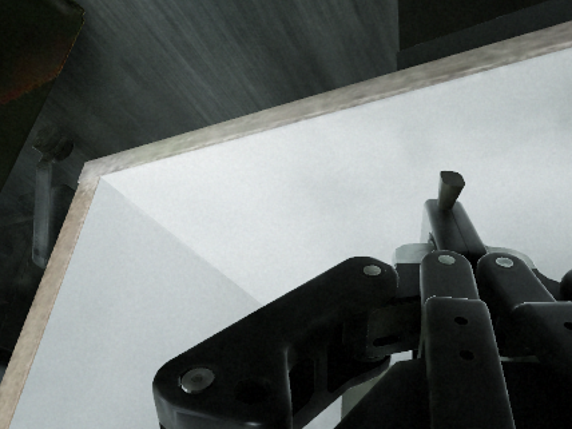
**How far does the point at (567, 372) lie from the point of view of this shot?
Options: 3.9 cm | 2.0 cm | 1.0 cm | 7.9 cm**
7.9 cm

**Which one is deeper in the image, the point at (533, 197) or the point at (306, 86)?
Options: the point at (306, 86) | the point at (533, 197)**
the point at (306, 86)

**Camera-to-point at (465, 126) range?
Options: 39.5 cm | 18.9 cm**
18.9 cm

